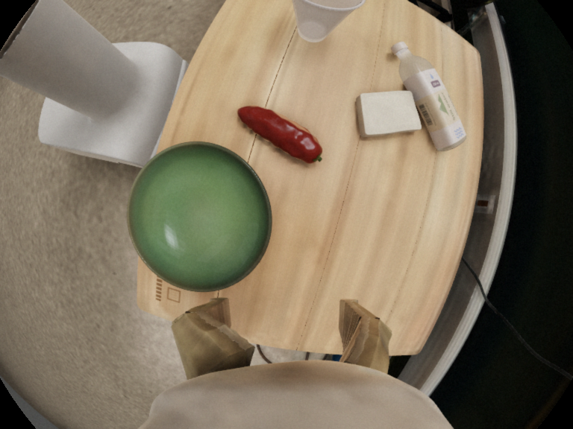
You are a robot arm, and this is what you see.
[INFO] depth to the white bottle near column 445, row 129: 0.301 m
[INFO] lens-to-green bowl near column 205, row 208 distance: 0.318 m
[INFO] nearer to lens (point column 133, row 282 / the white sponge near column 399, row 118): The white sponge near column 399, row 118
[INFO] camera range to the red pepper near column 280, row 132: 0.292 m
